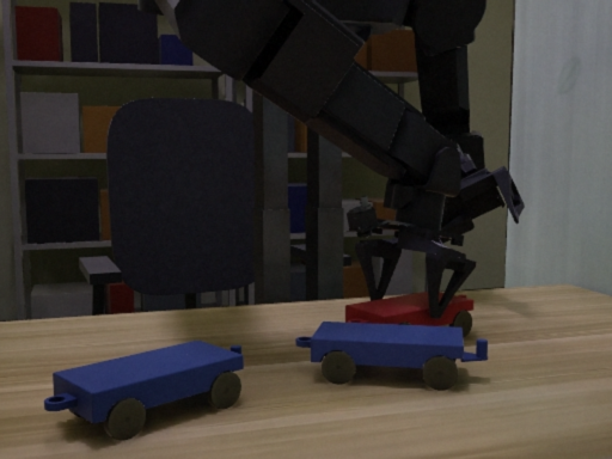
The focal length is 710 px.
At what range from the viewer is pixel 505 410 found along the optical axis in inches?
24.86

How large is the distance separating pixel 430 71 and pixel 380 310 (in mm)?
522

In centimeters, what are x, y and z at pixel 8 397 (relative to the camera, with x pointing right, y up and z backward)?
(-28.0, -15.8, -66.9)

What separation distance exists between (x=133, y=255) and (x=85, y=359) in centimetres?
119.4

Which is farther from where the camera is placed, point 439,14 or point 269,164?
point 269,164

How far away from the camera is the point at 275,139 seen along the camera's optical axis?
1.154 meters

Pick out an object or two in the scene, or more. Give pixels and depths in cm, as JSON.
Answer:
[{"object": "blue toy carriage", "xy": [340, 337], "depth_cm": 70.6}]

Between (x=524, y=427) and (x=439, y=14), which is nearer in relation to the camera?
(x=524, y=427)

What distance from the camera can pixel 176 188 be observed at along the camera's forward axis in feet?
6.609

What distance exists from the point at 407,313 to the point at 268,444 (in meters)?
0.300

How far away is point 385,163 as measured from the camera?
0.801 meters

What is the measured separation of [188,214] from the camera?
2.024m

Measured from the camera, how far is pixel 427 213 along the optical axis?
2.758 feet

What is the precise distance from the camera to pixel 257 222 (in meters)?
1.200

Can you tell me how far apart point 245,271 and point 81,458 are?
1.544 m

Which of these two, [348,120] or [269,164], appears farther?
[269,164]

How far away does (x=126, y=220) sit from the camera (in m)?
1.957

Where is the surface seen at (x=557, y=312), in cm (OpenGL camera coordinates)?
(35.6, -11.8, -100.5)
